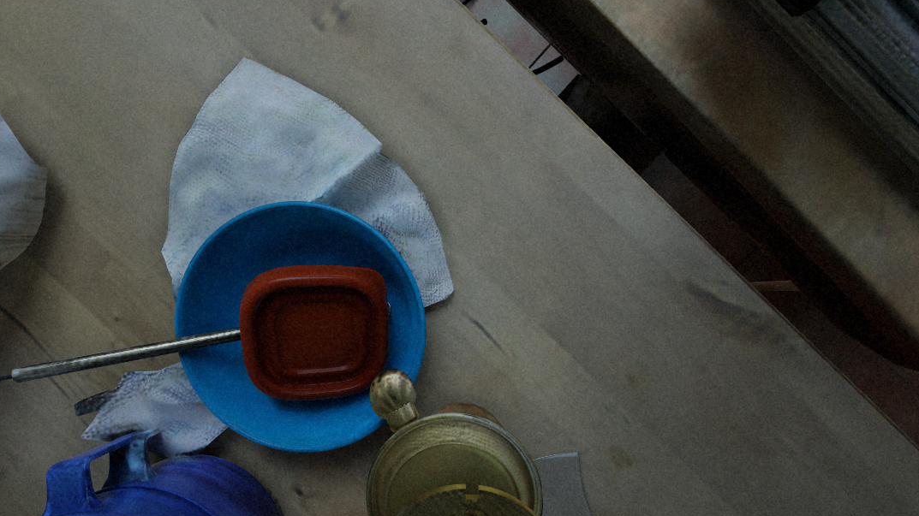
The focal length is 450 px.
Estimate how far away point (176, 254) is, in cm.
23.6
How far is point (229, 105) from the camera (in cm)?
22.7
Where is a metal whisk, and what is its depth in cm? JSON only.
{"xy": [31, 371], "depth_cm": 18.4}
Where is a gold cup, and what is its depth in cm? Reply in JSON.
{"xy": [397, 412], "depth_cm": 18.7}
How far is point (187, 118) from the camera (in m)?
0.240
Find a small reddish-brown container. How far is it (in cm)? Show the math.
Pixel: (308, 316)
Opposite edges: (239, 332), (388, 332)
Span in pixels = 388 − 239 = 149 px
True span ≈ 6.6 cm
Distance = focal length × true span / span in pixels = 450 × 6.6 / 149 = 19.9 cm
